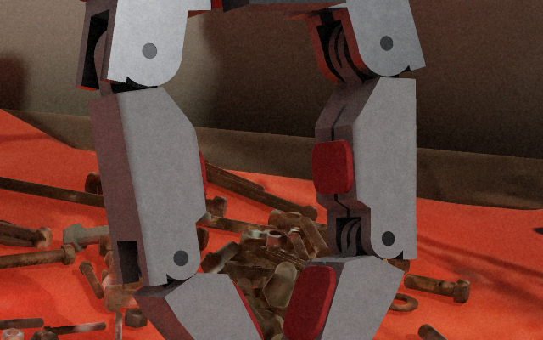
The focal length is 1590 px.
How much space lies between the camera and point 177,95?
0.968 meters

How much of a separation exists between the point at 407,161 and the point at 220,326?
0.103 metres

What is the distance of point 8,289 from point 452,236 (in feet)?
0.799

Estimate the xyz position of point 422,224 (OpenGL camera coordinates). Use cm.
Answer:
(8.0, -2.9, -84.4)

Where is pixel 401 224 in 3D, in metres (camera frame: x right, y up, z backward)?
(0.052, -0.022, -0.630)

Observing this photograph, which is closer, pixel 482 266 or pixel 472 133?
pixel 482 266

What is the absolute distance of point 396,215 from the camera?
0.629m

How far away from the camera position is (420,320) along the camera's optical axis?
728mm

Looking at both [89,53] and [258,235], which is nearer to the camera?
[89,53]

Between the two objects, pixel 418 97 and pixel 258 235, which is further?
pixel 418 97

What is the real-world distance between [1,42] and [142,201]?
402 millimetres

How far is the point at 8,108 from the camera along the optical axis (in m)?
0.971

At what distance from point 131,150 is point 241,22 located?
1.251ft

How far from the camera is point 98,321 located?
0.692m

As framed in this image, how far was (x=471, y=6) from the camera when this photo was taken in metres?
0.950

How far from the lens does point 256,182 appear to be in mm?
882

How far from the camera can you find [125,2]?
583 millimetres

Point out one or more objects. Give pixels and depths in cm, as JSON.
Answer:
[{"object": "long rusty bolt", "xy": [26, 258], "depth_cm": 73.2}, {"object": "short rusty bolt", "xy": [461, 287], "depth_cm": 74.1}, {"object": "long dark rod", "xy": [24, 184], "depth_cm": 82.1}]
